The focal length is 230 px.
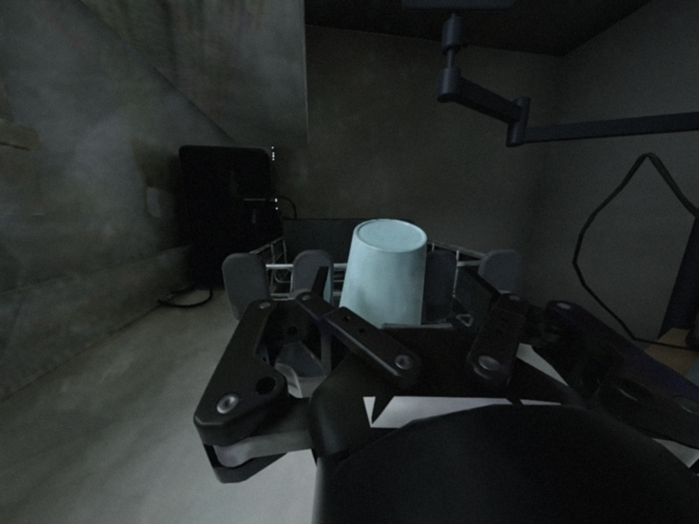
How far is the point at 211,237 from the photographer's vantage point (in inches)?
21.19

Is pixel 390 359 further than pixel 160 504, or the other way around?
pixel 160 504

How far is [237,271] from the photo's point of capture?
0.678 ft

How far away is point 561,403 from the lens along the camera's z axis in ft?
0.212

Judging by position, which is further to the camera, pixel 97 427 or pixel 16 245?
pixel 16 245

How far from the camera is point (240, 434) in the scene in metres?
0.061

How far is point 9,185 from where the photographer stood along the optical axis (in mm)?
243

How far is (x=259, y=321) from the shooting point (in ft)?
0.309

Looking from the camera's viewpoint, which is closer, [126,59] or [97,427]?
[97,427]

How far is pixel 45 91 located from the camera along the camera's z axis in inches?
11.40

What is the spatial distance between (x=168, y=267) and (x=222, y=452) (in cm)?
56.2

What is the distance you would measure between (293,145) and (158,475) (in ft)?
3.700

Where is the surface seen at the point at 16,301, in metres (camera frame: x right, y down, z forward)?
(-0.348, 0.041, 0.241)

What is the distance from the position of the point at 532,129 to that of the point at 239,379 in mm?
705

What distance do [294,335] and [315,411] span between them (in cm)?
5.0

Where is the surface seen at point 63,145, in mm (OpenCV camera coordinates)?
(-383, -156, 309)

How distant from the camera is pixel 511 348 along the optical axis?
75 millimetres

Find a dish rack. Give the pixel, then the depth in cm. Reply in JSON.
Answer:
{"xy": [238, 286], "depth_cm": 21.2}
